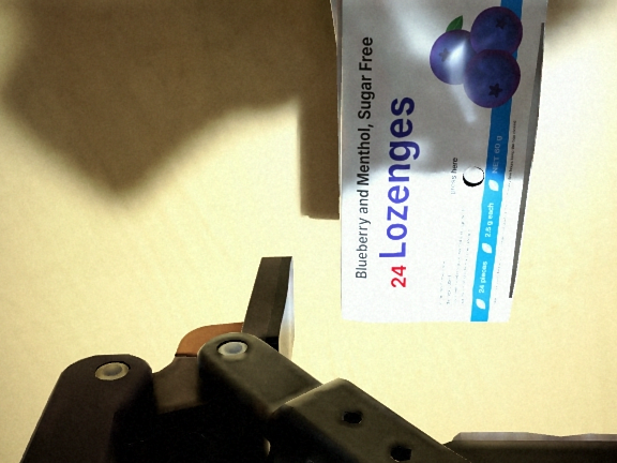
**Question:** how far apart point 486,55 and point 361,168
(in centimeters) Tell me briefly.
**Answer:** ~5.5 centimetres

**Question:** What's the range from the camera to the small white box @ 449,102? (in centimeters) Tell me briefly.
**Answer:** 22.2 centimetres from the camera.

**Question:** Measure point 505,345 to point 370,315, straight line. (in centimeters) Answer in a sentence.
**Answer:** I get 14.0 centimetres.

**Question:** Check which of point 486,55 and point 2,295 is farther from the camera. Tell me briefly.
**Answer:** Farther: point 2,295

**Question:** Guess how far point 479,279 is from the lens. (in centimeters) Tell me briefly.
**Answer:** Around 24.9 centimetres.

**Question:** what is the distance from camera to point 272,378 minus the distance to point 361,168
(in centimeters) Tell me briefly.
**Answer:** Approximately -12.9 centimetres.

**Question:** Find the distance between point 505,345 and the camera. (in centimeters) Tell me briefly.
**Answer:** About 36.5 centimetres.

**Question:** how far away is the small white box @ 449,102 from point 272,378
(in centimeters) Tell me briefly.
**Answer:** ~14.3 centimetres

